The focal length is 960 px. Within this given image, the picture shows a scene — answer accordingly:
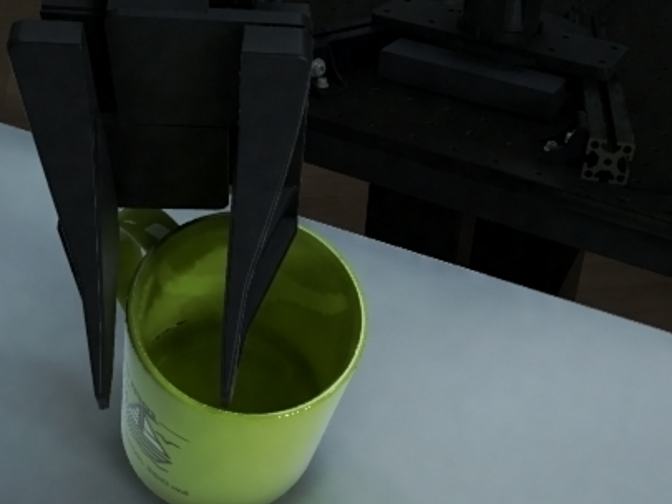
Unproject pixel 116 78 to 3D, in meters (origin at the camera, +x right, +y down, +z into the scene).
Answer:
(-0.068, -0.055, 0.304)

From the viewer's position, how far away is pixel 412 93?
0.721m

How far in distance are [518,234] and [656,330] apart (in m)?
0.701

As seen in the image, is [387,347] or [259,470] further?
[387,347]

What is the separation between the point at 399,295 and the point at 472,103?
22.4cm

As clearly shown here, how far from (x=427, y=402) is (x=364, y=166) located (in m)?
0.245

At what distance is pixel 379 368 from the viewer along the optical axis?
0.491 meters

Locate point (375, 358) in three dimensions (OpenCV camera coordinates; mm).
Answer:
(21, 55, 498)

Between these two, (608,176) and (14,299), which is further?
(608,176)

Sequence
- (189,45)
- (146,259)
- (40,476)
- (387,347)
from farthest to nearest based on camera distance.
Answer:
(387,347), (40,476), (146,259), (189,45)

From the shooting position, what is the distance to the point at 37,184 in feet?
2.075

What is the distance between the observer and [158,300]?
390 millimetres

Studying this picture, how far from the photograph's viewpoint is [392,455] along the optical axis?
439 millimetres

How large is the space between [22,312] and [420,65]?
1.143ft

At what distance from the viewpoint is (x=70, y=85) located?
11.20 inches

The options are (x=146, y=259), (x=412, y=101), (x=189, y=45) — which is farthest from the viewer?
(x=412, y=101)

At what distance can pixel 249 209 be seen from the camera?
307mm

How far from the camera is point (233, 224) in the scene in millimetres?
308

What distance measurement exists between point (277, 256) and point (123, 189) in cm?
6.1

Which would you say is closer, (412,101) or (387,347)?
(387,347)

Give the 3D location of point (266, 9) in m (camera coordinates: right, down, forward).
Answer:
(-0.022, -0.076, 0.297)

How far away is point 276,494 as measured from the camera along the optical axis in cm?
40.4

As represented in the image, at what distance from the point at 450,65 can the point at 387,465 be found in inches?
14.50
